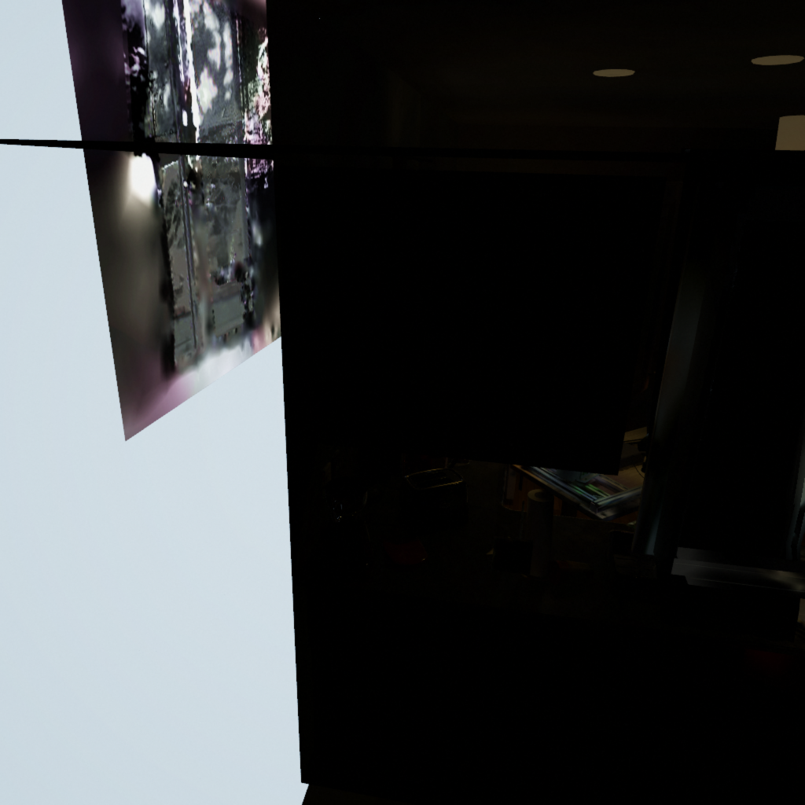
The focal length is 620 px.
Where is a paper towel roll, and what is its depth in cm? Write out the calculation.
Location: (535, 513)
Opposite edges: (536, 576), (541, 489)
Apparent span = sqrt((541 - 536)^2 + (576 - 489)^2) = 87 px
Real span: about 29.0 cm
Depth = focal length * real span / apparent span = 620 * 29.0 / 87 = 206.7 cm
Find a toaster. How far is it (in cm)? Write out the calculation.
Location: (419, 507)
Opposite edges: (398, 501), (468, 501)
Apparent span = 468 - 398 = 70 px
Real span: about 26.3 cm
Depth = focal length * real span / apparent span = 620 * 26.3 / 70 = 232.9 cm
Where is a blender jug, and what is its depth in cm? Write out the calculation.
Location: (345, 490)
Opposite edges: (344, 476), (350, 521)
Apparent span = sqrt((350 - 344)^2 + (521 - 476)^2) = 45 px
Real span: about 15.1 cm
Depth = focal length * real span / apparent span = 620 * 15.1 / 45 = 208.0 cm
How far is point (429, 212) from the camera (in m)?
1.546
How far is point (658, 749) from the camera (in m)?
2.055
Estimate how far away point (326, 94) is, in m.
1.918
